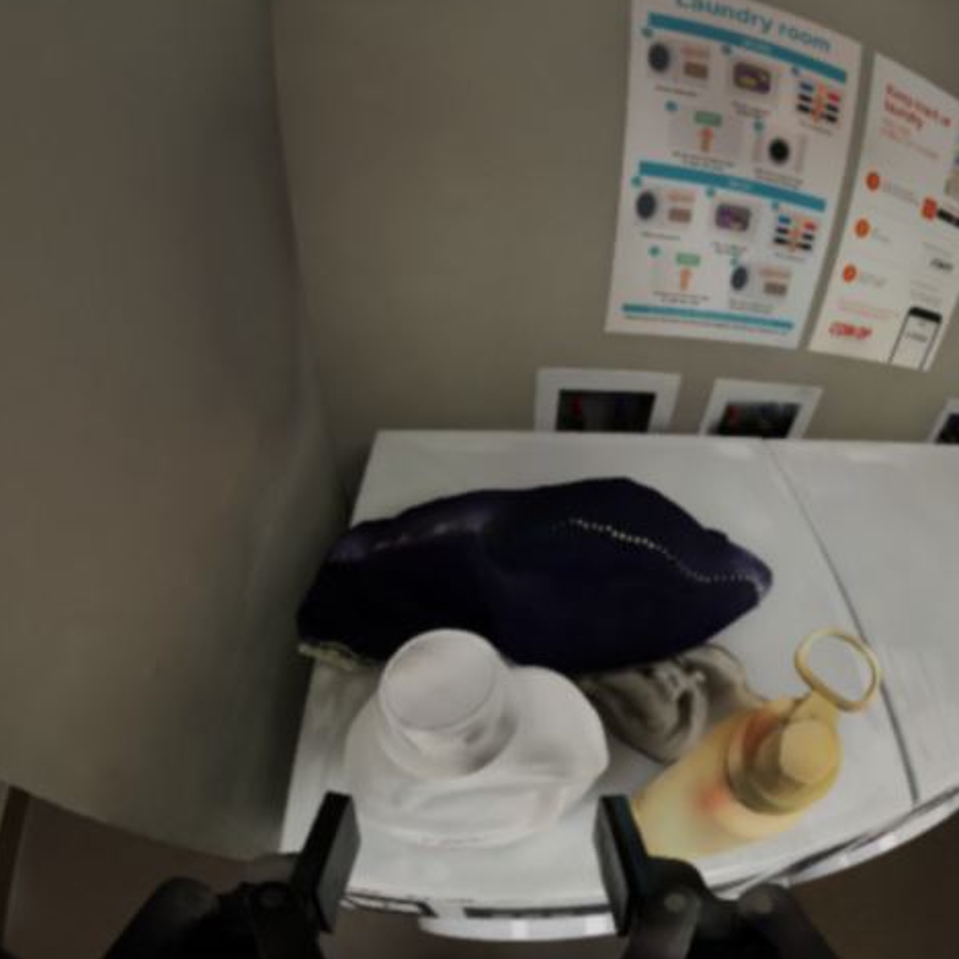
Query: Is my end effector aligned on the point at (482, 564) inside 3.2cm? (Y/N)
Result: Y.
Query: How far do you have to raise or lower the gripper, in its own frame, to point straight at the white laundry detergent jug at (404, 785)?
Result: You'd move 6.5cm down.
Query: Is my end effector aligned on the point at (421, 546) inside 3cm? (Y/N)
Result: N.
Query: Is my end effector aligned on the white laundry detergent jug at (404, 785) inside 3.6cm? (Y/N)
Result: N.
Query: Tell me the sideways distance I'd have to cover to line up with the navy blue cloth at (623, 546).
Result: It's 13.3cm right.
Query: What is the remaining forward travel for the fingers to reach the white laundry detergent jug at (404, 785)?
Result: Around 8.2cm forward.
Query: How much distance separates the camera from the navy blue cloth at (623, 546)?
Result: Its depth is about 43.7cm.
